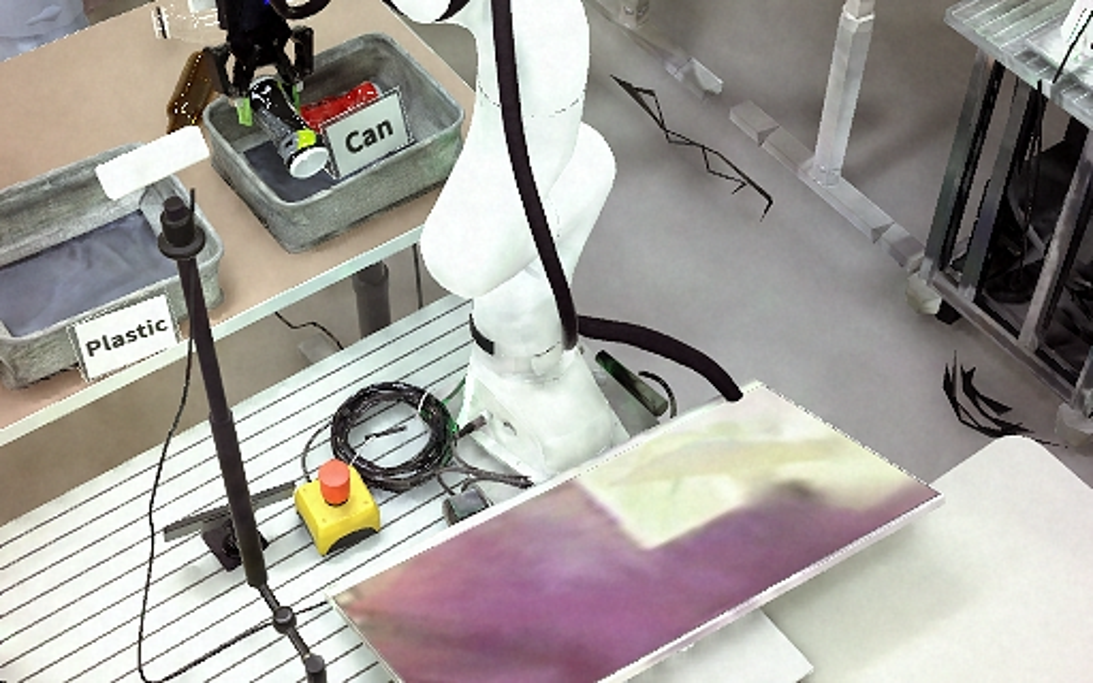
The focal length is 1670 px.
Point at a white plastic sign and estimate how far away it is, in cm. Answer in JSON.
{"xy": [112, 351], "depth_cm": 194.2}
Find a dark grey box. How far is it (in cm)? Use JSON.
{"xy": [453, 509], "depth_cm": 196.2}
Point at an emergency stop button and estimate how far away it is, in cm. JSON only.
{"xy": [331, 528], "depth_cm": 193.0}
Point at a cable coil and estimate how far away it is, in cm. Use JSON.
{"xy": [400, 391], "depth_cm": 207.9}
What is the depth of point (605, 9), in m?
3.689
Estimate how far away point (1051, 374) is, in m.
2.938
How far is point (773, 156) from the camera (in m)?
3.459
